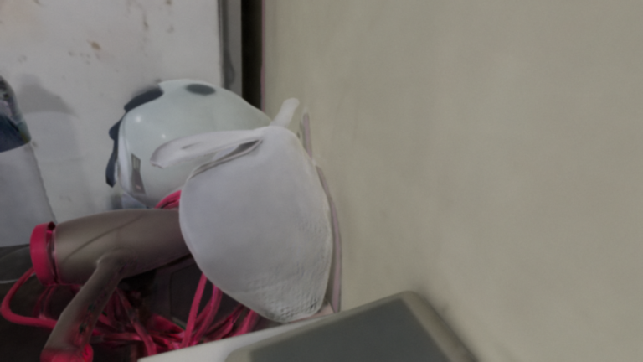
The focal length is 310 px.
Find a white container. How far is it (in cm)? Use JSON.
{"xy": [264, 178], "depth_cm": 26.7}
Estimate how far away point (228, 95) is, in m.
0.528
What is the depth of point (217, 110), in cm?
48.6
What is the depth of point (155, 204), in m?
0.482
